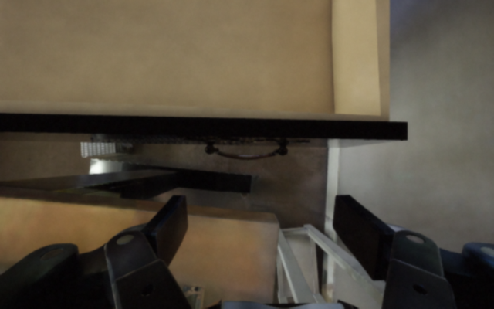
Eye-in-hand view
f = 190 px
<question>The point at (54, 5) right of the gripper?</question>
<answer>no</answer>
<question>The point at (194, 89) sideways from the fingers: how far? A rough figure will do.</question>
<answer>6 centimetres to the left</answer>
<question>Side offset from my fingertips to the point at (332, 96)? A rough figure will do.</question>
<answer>8 centimetres to the right</answer>
<question>How far away along the pointing direction is the point at (54, 5) from the gripper fingertips? A rough figure will do.</question>
<answer>12 centimetres</answer>
<question>What is the projected distance from the fingertips to the point at (194, 89) along the approach direction? A rough figure will do.</question>
<answer>10 centimetres</answer>
